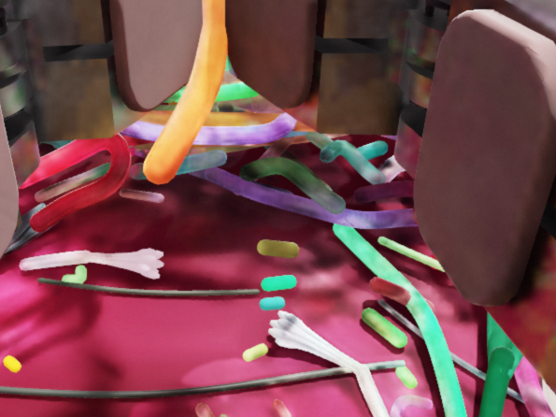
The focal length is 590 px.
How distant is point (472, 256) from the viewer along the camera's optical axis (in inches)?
2.68

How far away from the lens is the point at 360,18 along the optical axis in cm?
9.9

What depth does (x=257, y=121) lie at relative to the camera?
202mm

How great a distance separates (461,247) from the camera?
0.07m

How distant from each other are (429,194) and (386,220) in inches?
5.82

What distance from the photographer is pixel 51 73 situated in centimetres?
9.7

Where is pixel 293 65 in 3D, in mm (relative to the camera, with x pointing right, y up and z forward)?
(2, 25, 106)

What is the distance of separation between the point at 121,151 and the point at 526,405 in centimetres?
14.3

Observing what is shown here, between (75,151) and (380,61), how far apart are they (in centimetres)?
10.9

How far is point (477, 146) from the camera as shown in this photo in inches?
2.56

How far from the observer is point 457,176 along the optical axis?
0.07 meters

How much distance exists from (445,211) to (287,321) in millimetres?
130

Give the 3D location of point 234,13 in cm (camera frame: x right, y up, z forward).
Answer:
(-0.9, 4.0, 12.1)

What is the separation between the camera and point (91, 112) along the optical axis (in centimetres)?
10.2
